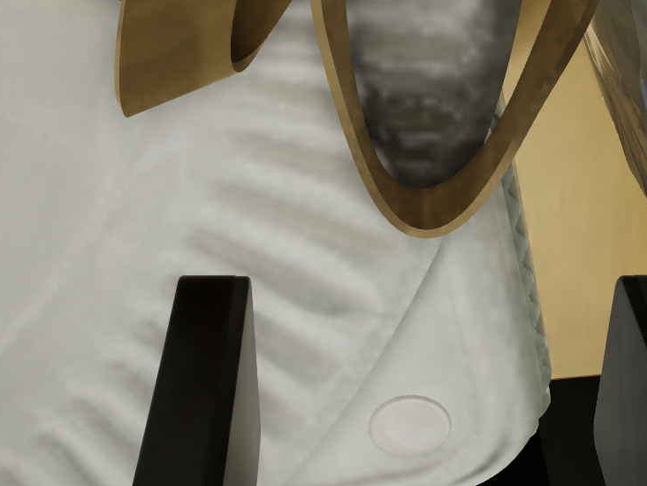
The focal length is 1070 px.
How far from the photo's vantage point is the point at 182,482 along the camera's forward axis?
0.256ft

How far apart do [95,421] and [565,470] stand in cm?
132.2

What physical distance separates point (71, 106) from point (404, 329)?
0.056m

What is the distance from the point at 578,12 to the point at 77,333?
7.7cm

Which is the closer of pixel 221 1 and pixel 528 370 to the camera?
pixel 221 1

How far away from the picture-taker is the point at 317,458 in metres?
0.167

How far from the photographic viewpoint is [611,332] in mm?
103

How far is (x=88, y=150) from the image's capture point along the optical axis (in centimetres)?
13.5

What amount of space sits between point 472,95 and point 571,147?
199 mm

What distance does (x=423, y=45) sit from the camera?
124mm

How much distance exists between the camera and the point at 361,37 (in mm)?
125

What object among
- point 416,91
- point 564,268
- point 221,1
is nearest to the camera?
point 221,1

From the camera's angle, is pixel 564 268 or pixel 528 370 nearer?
pixel 528 370

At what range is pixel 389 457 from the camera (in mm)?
166

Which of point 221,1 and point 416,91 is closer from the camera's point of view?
point 221,1

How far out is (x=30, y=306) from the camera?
14.4 cm

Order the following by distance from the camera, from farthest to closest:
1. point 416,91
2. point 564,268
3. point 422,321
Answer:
point 564,268 → point 422,321 → point 416,91

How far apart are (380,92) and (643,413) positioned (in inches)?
2.11

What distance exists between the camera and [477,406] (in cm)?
15.9

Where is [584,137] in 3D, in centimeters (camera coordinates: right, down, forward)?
(7.8, -3.1, 31.6)

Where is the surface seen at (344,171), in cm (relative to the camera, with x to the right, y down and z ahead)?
(0.3, -0.9, 13.4)

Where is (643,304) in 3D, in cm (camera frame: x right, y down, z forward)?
(2.9, 0.6, 9.5)
